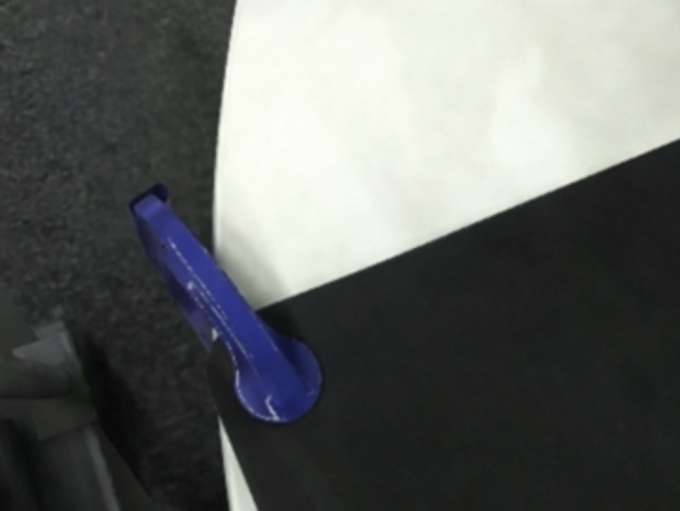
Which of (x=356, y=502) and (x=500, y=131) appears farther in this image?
(x=500, y=131)

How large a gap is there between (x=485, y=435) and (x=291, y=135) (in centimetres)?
12.4

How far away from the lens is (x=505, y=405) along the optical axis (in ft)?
0.86

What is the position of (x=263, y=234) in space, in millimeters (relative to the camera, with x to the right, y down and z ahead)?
(-28, -8, 257)

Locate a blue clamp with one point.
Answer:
[291, 377]

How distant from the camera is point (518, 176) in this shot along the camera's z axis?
0.28 m

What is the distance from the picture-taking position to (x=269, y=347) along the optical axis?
225 millimetres

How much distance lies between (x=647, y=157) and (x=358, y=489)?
6.39 inches

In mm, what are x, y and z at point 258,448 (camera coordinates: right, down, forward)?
(-28, 64, 240)

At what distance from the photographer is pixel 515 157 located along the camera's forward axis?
0.28 meters

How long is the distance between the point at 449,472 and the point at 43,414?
0.70 metres

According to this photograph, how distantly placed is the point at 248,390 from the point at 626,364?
0.13 m

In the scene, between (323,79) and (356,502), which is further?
(323,79)

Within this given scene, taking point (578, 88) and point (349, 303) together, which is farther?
point (578, 88)

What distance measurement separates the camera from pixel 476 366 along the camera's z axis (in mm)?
262

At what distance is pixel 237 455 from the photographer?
238 millimetres

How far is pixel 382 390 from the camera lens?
25.3 centimetres

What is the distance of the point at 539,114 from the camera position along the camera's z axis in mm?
289
